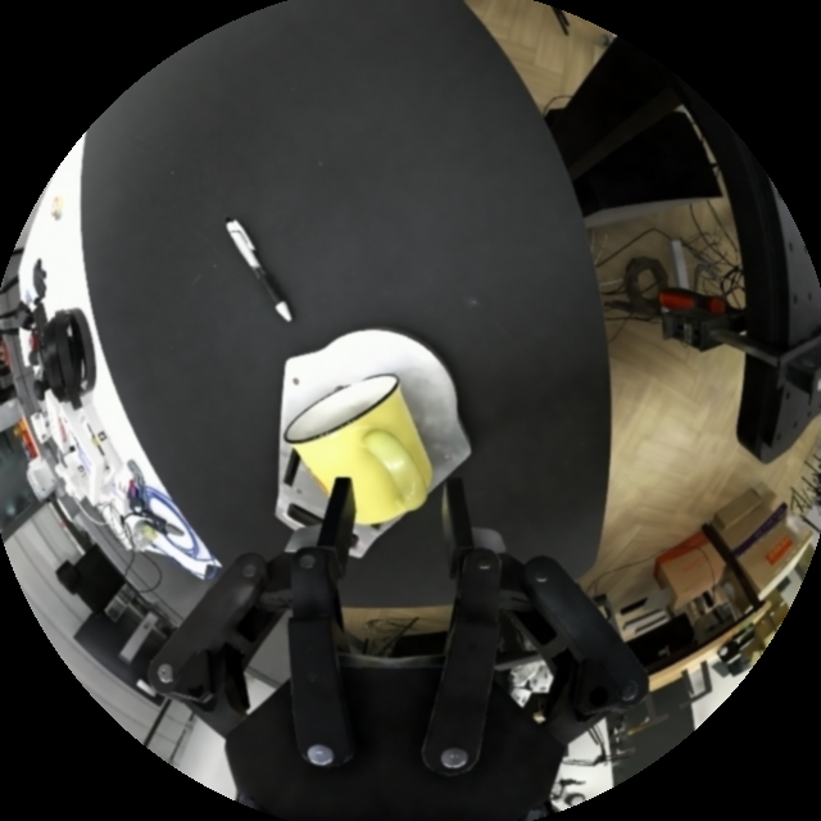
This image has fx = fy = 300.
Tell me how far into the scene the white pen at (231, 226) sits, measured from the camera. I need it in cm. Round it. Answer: The estimated depth of the white pen at (231, 226) from the camera is 21 centimetres.
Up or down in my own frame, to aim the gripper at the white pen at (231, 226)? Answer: In the tool frame, pointing straight at the white pen at (231, 226) requires the gripper to move up.
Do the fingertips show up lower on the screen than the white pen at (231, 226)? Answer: Yes.
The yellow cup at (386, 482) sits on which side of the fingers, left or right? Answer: The yellow cup at (386, 482) is positioned to the gripper's left.
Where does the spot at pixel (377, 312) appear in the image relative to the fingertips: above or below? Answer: The spot at pixel (377, 312) appears above the fingertips in the image.
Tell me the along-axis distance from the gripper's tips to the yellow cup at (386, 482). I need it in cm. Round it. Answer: The fingertips would come level with the yellow cup at (386, 482) after a forward move of 5 centimetres.
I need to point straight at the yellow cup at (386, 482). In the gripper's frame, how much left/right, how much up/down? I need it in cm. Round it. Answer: In gripper coordinates, pointing the fingers straight at the yellow cup at (386, 482) calls for a shift of 1 centimetre to the left and 4 centimetres down.
